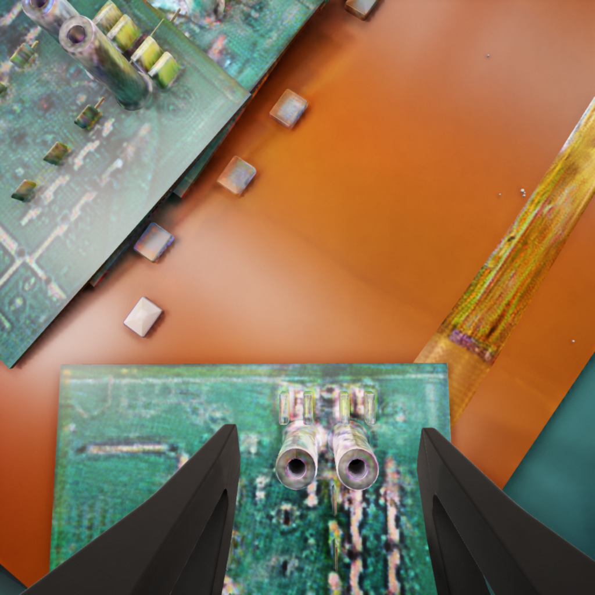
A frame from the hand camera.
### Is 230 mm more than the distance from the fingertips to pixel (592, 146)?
Yes.

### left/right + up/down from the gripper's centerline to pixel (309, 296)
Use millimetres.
6 mm to the left and 16 mm up.

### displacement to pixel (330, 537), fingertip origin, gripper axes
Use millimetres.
2 mm to the right, 45 mm down and 6 mm forward.

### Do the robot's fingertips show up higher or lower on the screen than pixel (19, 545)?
Higher.

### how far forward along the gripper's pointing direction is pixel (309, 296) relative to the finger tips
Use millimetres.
~51 mm.

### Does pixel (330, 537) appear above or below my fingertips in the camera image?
Below.

